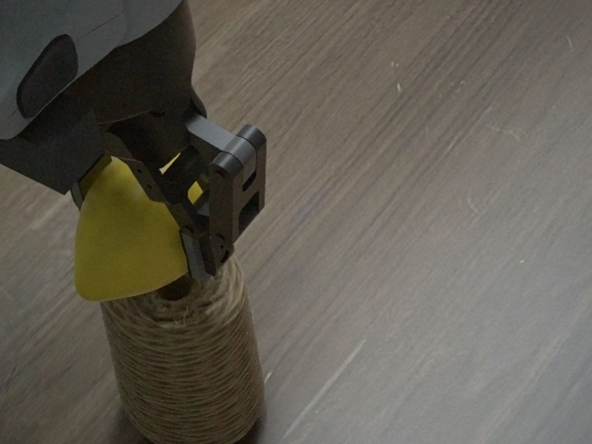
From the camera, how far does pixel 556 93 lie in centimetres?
108.7

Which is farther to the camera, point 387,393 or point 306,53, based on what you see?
point 306,53

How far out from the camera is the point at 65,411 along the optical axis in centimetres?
98.5

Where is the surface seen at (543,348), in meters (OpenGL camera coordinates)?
(0.126, -0.064, -0.980)

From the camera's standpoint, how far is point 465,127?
1.078 metres

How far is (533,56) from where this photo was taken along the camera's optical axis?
1.106 m

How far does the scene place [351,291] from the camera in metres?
1.014

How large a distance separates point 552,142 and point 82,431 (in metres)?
0.304

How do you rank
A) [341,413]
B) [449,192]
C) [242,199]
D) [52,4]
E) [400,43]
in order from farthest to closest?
[400,43], [449,192], [341,413], [242,199], [52,4]

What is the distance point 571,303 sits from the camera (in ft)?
3.265

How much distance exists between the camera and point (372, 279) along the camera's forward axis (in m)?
1.018

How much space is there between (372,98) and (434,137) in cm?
4.7

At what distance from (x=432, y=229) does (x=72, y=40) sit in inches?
14.75

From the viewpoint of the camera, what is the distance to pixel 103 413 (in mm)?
982

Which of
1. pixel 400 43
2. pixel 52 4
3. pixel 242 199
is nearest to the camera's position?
pixel 52 4

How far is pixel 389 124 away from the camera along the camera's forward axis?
108.5cm

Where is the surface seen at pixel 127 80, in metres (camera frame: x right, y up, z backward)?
(-0.065, 0.055, -0.748)

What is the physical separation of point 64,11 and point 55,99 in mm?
37

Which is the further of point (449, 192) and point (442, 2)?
point (442, 2)

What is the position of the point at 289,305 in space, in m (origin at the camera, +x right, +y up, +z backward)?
(-0.003, -0.044, -1.013)

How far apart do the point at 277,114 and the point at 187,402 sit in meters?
0.240

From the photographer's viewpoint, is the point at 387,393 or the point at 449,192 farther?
the point at 449,192
